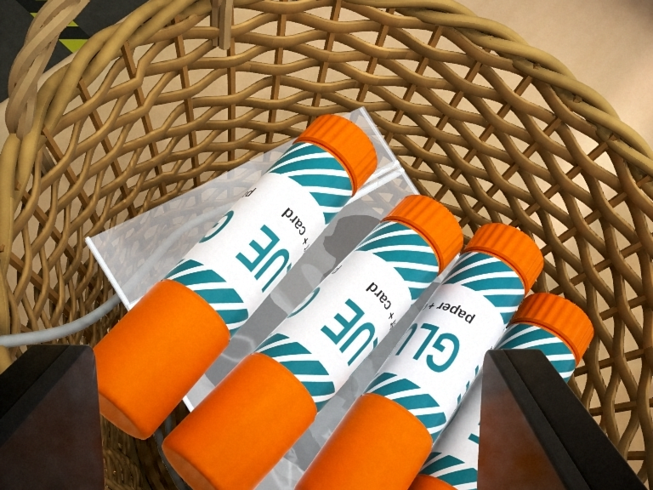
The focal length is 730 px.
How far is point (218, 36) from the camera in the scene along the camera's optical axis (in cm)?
18.5

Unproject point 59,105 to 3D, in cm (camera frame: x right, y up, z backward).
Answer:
(-5.8, 3.0, -15.7)

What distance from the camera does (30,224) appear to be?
263 millimetres

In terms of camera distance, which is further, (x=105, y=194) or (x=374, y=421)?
(x=105, y=194)

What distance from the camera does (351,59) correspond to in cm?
20.4

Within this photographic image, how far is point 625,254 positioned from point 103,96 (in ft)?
0.450

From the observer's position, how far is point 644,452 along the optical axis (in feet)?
0.583

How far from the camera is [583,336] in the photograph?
0.178 metres

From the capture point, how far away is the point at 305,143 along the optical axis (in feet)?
0.549

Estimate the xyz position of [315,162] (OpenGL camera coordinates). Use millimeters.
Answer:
(-2, 18, -163)

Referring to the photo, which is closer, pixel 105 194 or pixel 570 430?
pixel 570 430

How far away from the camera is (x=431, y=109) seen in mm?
213

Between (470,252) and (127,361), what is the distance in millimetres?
88

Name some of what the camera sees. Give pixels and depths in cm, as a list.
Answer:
- wicker basket (34,118): 15.2 cm
- orange glue stick (333,158): 16.5 cm

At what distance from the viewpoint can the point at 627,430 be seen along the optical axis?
18.6 cm

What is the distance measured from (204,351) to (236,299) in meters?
0.012

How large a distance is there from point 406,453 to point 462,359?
26mm

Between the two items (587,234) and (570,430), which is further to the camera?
(587,234)
